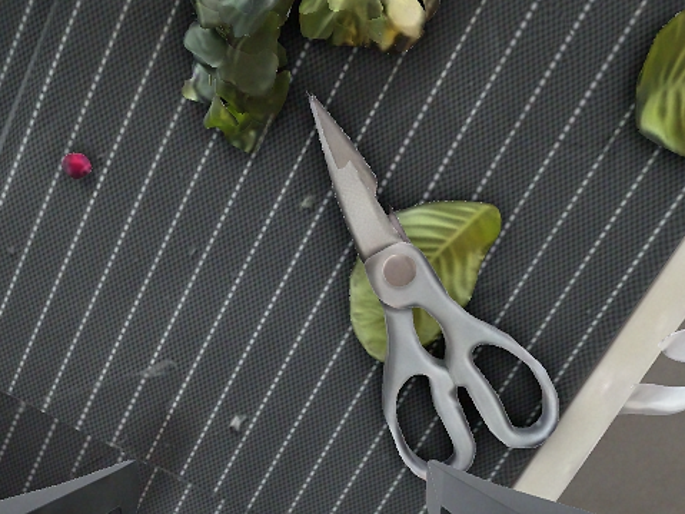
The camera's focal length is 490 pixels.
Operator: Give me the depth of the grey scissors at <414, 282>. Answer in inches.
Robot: 8.8
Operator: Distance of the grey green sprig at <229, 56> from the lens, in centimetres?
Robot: 20.4
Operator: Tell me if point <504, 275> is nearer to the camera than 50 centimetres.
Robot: yes
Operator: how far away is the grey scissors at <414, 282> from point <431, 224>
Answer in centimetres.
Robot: 3.0
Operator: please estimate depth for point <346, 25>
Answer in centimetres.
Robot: 21.0
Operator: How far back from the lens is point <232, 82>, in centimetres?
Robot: 20.8
